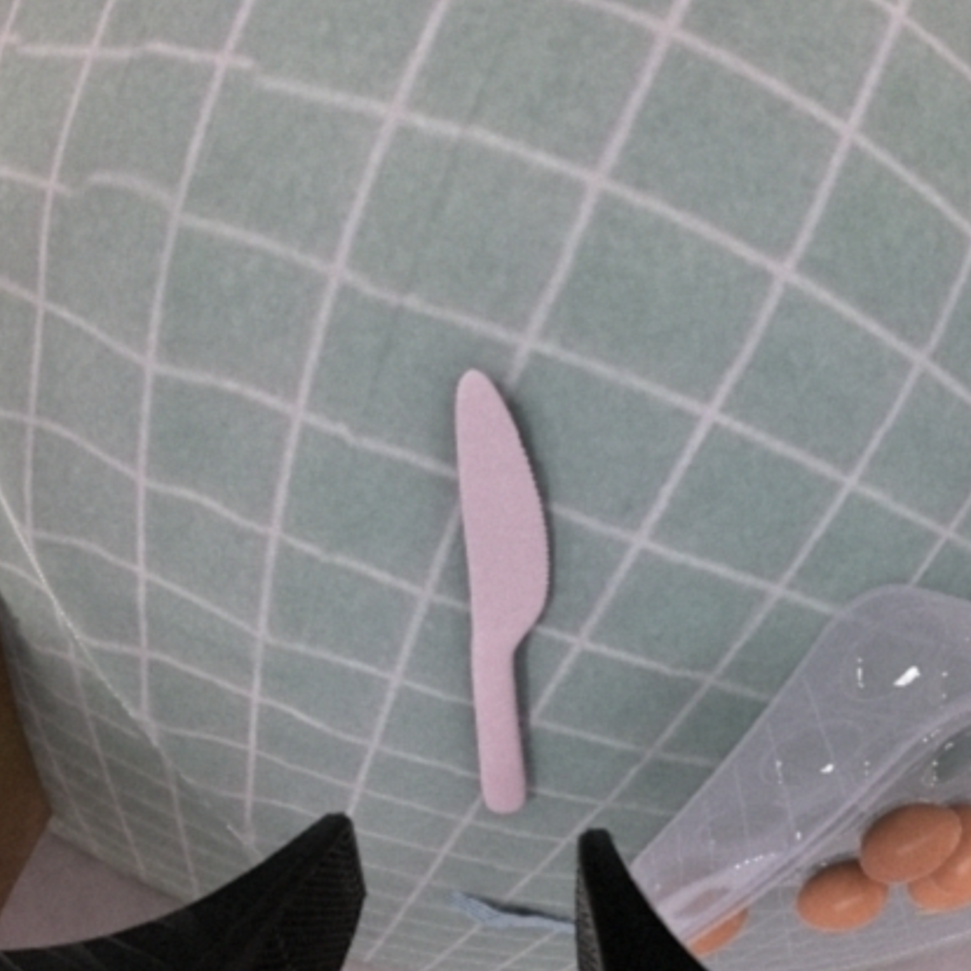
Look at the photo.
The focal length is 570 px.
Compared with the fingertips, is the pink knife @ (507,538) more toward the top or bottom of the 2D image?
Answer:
Top
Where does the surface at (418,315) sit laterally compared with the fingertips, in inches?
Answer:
left: 0.6
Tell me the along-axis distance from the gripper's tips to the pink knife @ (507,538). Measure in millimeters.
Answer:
62
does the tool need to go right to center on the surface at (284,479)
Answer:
No
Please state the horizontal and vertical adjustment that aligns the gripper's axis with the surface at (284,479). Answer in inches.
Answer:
left: 2.2 and up: 2.6
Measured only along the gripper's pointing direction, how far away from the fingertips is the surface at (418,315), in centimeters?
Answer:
4.6
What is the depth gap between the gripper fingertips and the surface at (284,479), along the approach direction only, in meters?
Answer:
0.062
